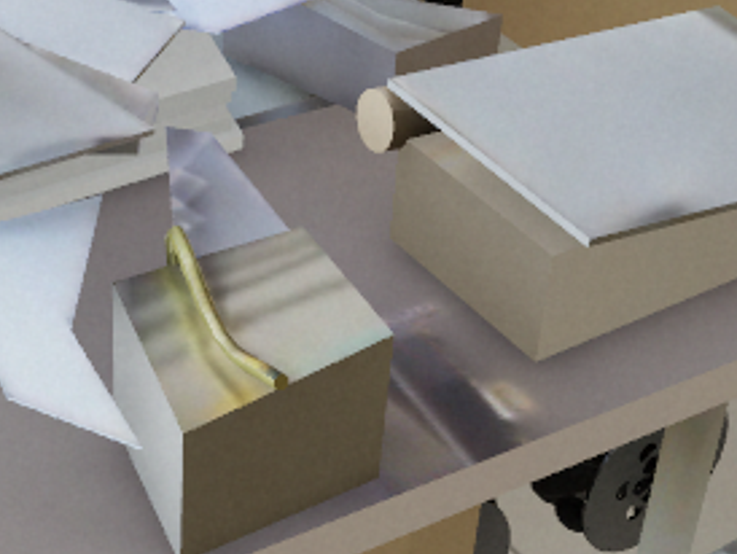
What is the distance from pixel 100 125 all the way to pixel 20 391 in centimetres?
14.1

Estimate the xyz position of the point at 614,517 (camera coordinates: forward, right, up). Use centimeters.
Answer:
(160.2, 22.1, -21.6)

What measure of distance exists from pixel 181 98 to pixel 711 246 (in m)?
0.197

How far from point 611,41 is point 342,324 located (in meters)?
0.204

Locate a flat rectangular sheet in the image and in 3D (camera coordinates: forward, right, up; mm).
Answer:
(644, 192), at (572, 88, 27)

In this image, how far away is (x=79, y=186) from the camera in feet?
2.113

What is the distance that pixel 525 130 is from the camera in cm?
59.1

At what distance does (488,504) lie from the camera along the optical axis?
146.4 centimetres

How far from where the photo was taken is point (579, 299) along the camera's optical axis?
58.6 centimetres

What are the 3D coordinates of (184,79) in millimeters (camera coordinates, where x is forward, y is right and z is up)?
(660, -67, 72)

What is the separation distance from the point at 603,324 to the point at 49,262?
20.0cm

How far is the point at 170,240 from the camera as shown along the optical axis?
20.67 inches

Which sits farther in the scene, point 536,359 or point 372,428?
point 536,359

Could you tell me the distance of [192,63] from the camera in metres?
0.670

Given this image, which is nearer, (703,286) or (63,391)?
(63,391)

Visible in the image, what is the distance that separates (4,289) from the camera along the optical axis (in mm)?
471

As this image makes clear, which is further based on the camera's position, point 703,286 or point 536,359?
point 703,286

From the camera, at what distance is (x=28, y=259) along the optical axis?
1.600 feet
